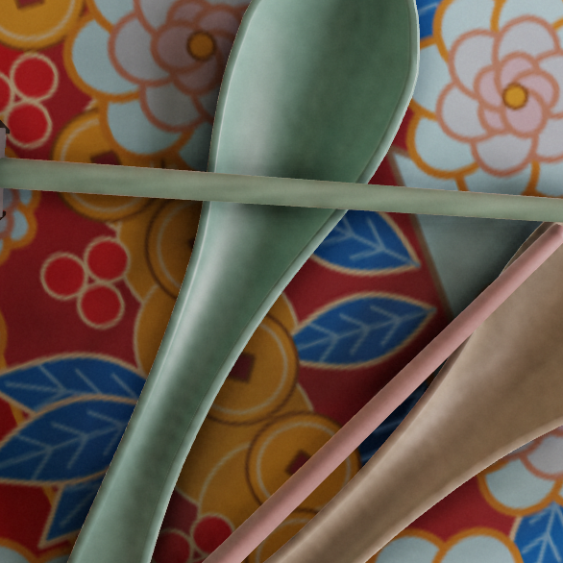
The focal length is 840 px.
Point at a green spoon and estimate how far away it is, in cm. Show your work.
Location: (305, 108)
Edge pixels: (231, 49), (418, 74)
Size in the image = √((418 - 231)² + (74 - 49)²) = 189 px
Actual size ≈ 3.5 cm
Distance = focal length · actual size / size in the image = 840 · 3.5 / 189 = 15.6 cm
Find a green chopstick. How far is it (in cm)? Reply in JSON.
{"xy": [149, 183], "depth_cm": 14.9}
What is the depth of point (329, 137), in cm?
17.0
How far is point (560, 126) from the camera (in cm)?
17.5
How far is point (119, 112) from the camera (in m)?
0.17
